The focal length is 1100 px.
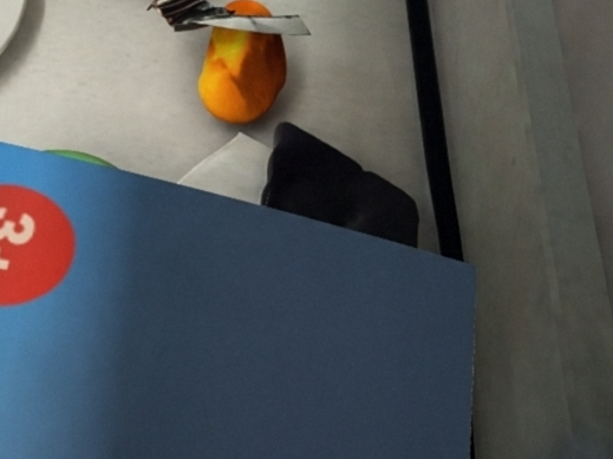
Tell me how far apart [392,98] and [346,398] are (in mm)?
296

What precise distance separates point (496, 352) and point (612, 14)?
12.8 centimetres

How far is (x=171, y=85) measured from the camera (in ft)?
1.68

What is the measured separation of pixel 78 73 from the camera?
503 millimetres

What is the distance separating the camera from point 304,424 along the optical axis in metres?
0.25

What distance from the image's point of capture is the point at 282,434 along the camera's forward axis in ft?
0.82

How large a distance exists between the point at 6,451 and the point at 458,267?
4.96 inches

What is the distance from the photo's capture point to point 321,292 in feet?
0.90

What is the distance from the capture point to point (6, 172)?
0.865 ft

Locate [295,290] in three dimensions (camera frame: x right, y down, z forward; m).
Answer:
(-0.003, 0.015, 0.270)

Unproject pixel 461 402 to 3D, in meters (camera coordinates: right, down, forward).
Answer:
(0.036, 0.041, 0.270)

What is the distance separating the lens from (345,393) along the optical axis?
0.854ft

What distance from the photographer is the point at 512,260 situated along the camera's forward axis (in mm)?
412

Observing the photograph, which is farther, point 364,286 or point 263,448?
point 364,286

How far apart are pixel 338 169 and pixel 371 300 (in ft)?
0.65

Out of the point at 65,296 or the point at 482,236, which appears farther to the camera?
the point at 482,236

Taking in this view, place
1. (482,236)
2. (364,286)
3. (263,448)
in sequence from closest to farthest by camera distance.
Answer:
(263,448) < (364,286) < (482,236)

